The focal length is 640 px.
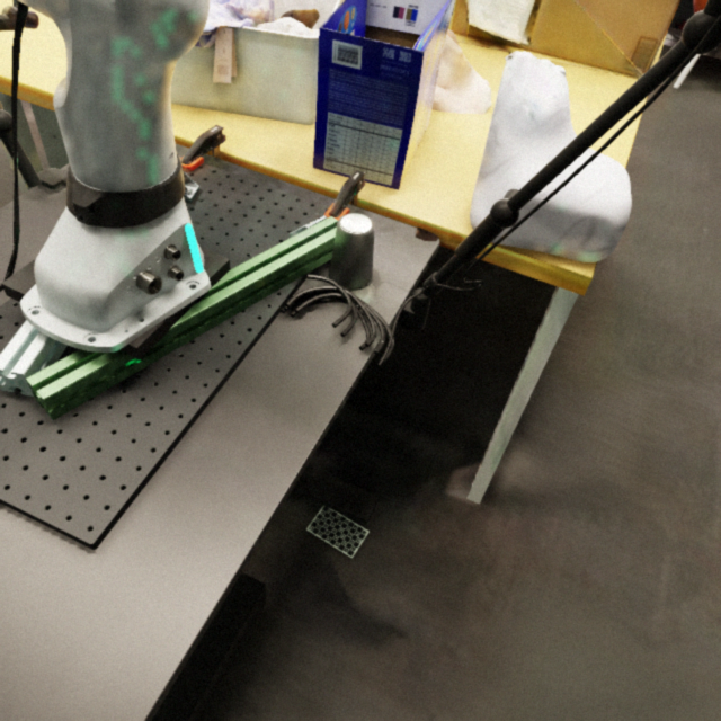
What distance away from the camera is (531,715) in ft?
4.04

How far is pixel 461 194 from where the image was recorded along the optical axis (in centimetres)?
108.0

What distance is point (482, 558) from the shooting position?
1.44m

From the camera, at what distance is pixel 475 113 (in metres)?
1.27

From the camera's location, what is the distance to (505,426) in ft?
4.25

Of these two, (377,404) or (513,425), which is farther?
(377,404)

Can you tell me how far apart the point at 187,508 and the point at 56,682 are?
185 mm

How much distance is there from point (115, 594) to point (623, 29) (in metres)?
1.46

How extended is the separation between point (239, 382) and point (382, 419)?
0.93 m

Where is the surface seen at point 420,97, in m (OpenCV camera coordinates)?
(0.093, -0.405, 0.977)

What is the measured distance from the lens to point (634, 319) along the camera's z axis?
2.01 meters

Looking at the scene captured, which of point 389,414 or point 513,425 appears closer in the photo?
point 513,425

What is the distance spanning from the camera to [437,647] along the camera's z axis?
51.19 inches

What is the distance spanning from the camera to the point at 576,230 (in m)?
0.93

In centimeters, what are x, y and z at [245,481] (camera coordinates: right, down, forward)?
(-12.4, 13.0, 68.3)

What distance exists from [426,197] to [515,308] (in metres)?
1.01
